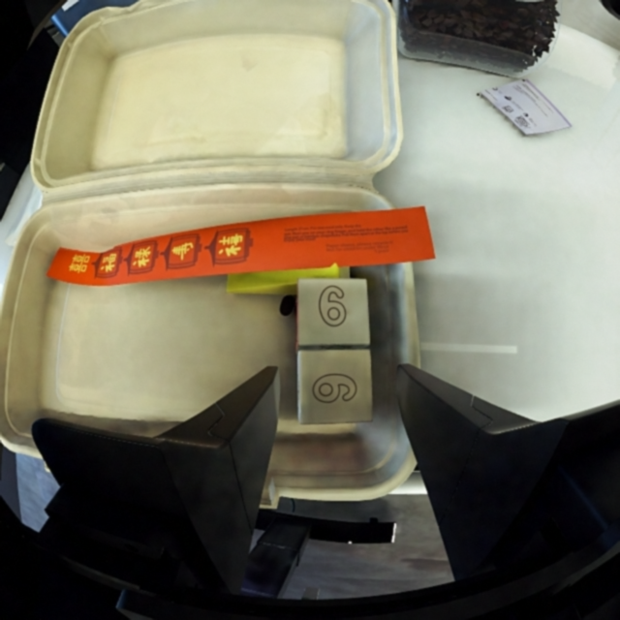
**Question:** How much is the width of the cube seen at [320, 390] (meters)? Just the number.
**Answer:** 0.030

